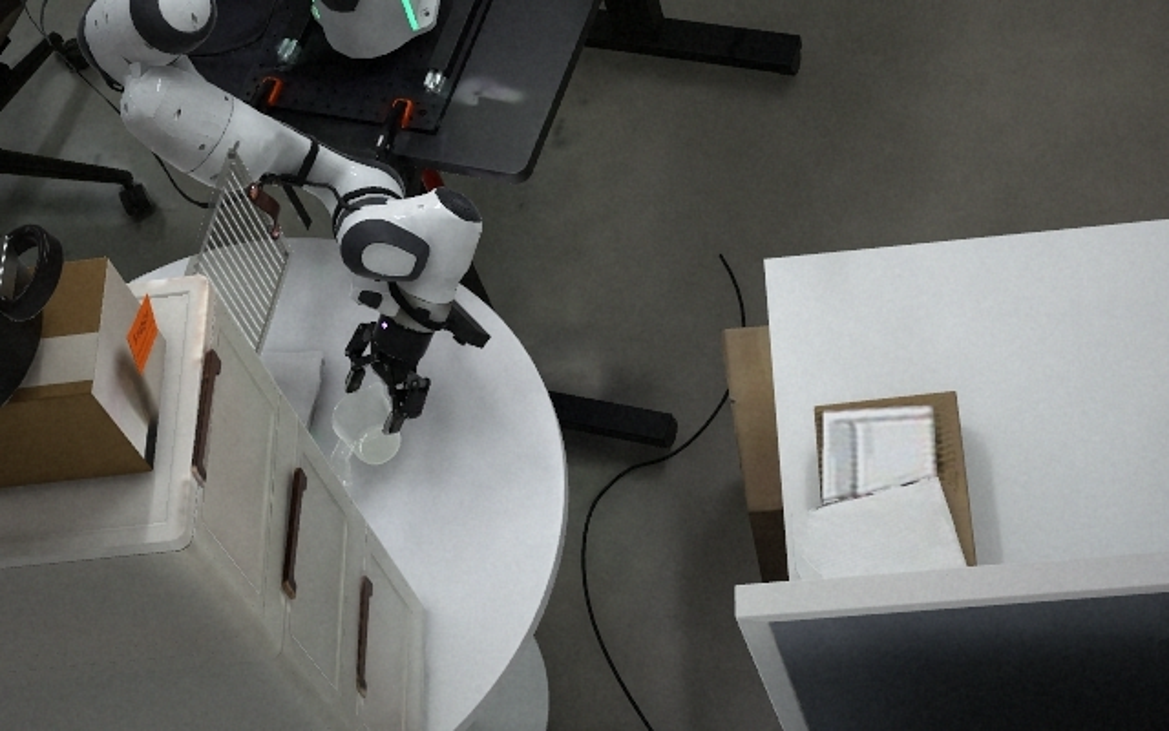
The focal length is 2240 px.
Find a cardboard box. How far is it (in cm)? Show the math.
Pixel: (90, 357)
Edges: (83, 259), (83, 478)
Apparent size = 478 − 259 = 219 px
Physical size ≈ 21.3 cm
Distance = focal length × physical size / apparent size = 2240 × 21.3 / 219 = 217.9 cm
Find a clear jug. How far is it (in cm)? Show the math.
Pixel: (360, 413)
Edges: (346, 396), (371, 464)
Apparent size = √((371 − 346)² + (464 − 396)²) = 72 px
Physical size ≈ 9.9 cm
Distance = focal length × physical size / apparent size = 2240 × 9.9 / 72 = 308.0 cm
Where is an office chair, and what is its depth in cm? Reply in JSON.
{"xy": [130, 205], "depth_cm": 429.1}
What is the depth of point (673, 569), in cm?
371.5
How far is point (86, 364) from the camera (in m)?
2.028
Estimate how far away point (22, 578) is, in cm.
216.4
